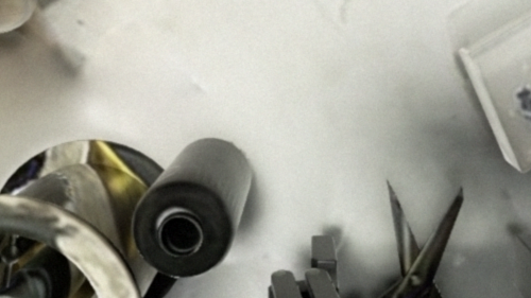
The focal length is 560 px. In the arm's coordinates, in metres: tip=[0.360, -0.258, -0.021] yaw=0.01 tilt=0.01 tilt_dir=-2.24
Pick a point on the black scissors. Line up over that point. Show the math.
Black scissors: at (401, 295)
Spot straight below the gripper: (412, 236)
Offset right in the image ~ -0.004 m
Offset up in the image ~ -0.023 m
Image right, in the arm's axes = (cos(yaw), sin(yaw)) = (cos(0.01), sin(0.01)) = (1.000, 0.010)
Image up, in the arm's axes = (-sin(yaw), cos(yaw)) = (-0.010, 1.000)
Move = offset right * image right + offset up * image up = -0.004 * (1.000, 0.010) + (-0.023) * (-0.010, 1.000) = (-0.004, -0.023) m
New position = tip + move = (0.360, -0.258) + (-0.004, -0.023) = (0.356, -0.281) m
Length of the move = sqrt((-0.004)**2 + (-0.023)**2) = 0.023 m
Already lined up (within 0.02 m)? 0.023 >= 0.02, so no
